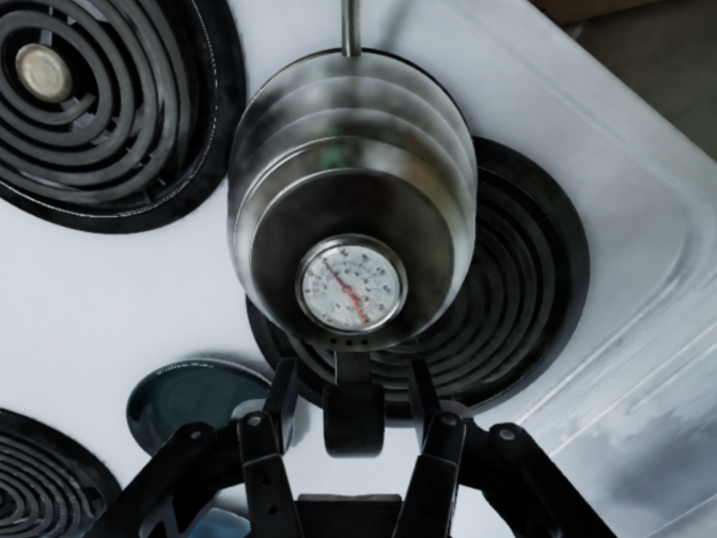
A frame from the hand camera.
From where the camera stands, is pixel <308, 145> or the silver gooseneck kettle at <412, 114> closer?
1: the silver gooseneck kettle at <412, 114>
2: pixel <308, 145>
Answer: 2
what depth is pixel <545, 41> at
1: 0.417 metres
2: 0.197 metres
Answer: 2
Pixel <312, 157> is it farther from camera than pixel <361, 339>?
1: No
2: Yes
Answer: 1
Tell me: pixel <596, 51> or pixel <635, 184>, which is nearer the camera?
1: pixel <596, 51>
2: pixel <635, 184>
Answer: 2
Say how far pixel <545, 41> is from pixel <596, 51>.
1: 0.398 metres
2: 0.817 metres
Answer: 2
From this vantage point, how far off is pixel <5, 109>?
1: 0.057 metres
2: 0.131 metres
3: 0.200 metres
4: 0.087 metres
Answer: 3
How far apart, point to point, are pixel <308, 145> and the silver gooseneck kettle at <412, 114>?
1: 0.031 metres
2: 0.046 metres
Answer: 2
